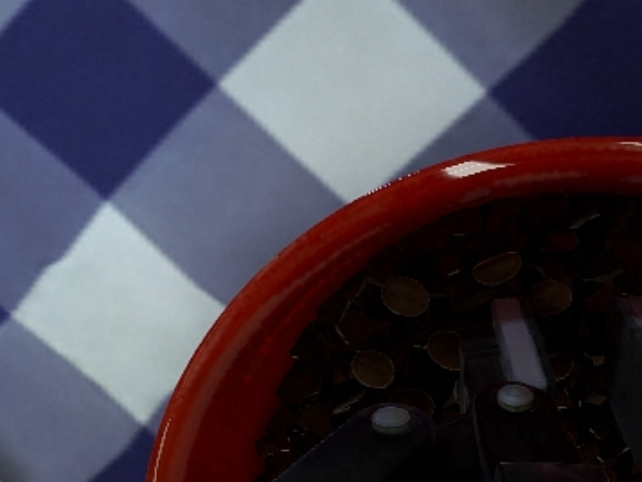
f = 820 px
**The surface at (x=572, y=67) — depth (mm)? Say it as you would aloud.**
One hundred seventy-six millimetres

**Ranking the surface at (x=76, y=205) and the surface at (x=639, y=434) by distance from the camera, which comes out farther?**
The surface at (x=76, y=205)

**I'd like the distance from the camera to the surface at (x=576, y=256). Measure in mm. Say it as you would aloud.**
One hundred seventy millimetres

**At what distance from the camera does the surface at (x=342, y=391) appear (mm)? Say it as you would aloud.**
One hundred eighty-two millimetres

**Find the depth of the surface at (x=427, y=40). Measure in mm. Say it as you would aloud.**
One hundred seventy-eight millimetres

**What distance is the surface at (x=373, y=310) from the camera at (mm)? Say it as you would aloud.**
One hundred eighty millimetres

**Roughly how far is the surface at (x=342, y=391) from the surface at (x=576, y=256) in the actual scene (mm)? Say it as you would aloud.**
Fifty-eight millimetres

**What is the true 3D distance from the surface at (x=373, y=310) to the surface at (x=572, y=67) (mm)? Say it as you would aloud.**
Sixty-nine millimetres

